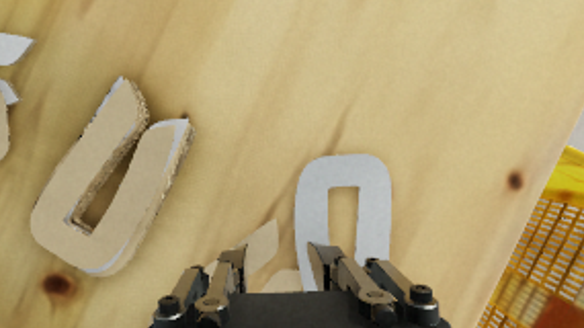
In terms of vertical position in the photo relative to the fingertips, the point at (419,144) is further up.
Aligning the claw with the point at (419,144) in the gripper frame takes 10 centimetres right and 6 centimetres up.
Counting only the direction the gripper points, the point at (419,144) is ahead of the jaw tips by 3 centimetres.
